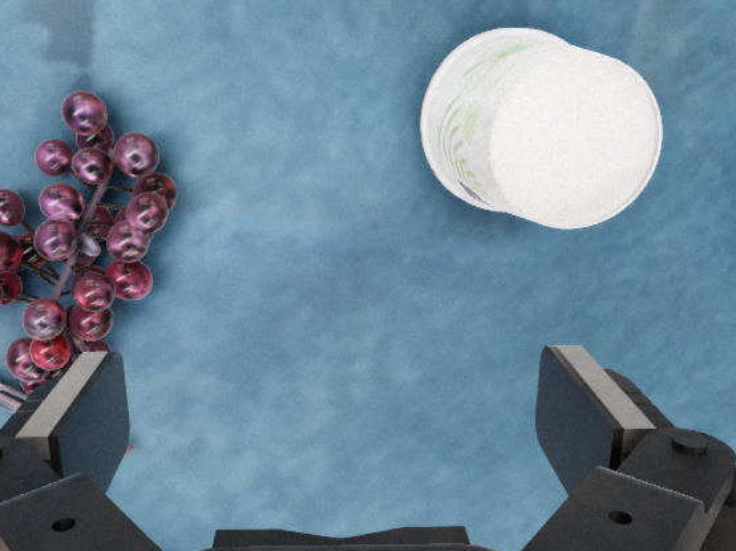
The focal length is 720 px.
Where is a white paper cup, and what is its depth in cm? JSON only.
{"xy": [520, 86], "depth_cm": 21.8}
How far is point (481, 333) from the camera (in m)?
0.33
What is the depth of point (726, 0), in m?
0.29
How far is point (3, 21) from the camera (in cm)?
29.4
